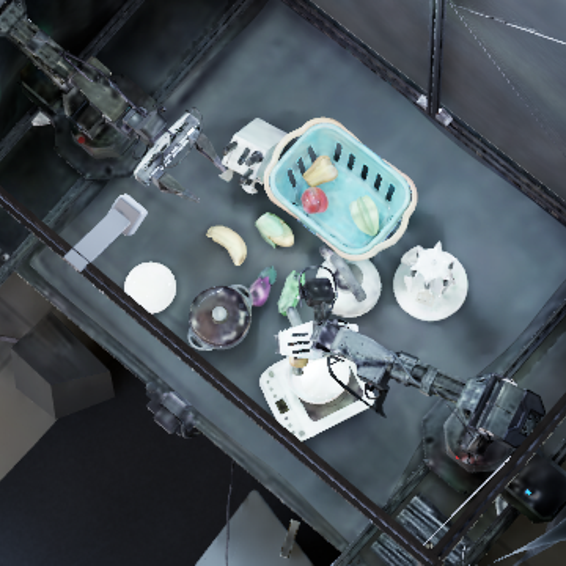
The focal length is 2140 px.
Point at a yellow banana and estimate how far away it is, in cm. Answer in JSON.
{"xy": [220, 231], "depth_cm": 408.2}
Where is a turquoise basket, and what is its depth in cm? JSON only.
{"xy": [341, 235], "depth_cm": 408.6}
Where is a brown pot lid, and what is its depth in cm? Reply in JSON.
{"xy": [230, 313], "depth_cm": 401.1}
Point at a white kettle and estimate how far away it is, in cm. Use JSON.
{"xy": [370, 297], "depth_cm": 401.1}
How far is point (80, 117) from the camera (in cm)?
402.5
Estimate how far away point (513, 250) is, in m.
4.05
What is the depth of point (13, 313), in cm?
491.2
